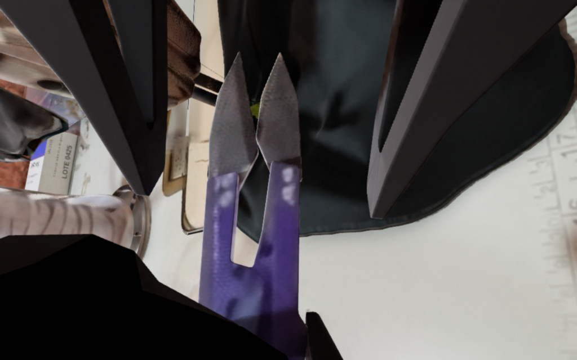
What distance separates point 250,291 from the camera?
120 millimetres

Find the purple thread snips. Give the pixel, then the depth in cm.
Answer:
[231, 147], 13.4 cm

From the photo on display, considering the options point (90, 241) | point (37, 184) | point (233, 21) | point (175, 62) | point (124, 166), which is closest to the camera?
point (90, 241)

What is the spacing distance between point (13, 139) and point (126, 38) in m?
0.12

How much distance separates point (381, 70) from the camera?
0.23 meters

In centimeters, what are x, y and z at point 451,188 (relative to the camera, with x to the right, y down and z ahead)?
(6.7, 0.3, 19.9)

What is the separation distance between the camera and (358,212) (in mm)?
221

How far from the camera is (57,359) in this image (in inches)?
0.80

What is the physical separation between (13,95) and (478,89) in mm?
178

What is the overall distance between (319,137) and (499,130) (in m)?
0.09

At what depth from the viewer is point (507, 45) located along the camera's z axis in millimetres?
70

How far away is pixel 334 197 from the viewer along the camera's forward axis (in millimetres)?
228

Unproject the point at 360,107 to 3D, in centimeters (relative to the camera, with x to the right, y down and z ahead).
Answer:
(3.5, -3.6, 23.5)

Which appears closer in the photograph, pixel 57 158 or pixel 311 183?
pixel 311 183

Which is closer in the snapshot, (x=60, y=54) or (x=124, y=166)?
(x=60, y=54)

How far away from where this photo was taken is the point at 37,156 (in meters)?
0.51

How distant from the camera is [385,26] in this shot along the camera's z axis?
22.1 cm

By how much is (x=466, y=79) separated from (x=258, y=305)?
0.07m
